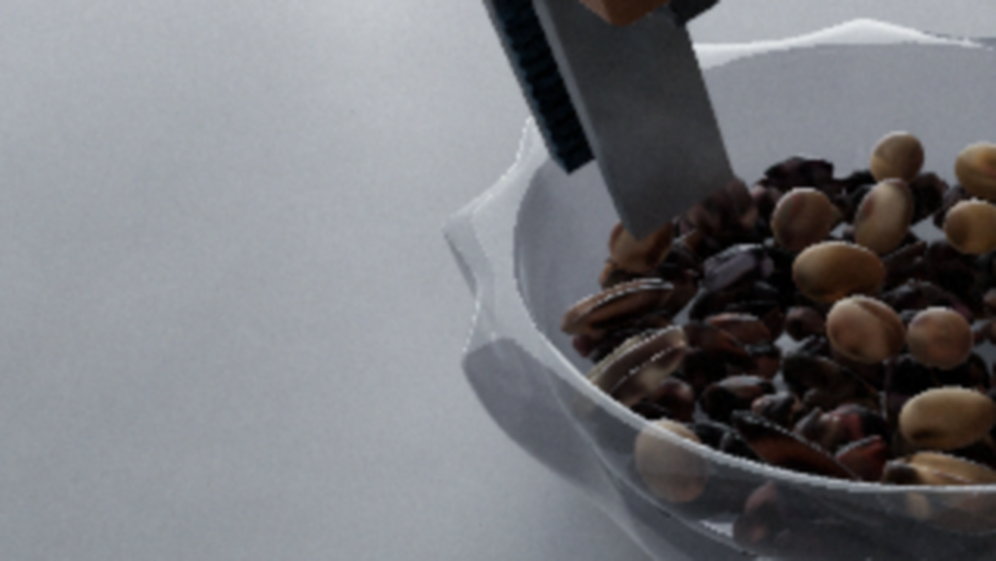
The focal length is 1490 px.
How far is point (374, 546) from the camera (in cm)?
30.9
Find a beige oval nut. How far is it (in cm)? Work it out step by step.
Pixel: (828, 283)
Endpoints: (793, 272), (882, 272)
Size in the image = 882 - 793 = 89 px
Real size ≈ 1.9 cm
Depth = focal length · real size / size in the image = 1490 · 1.9 / 89 = 31.8 cm
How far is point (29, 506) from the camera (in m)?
0.33
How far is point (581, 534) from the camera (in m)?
0.31
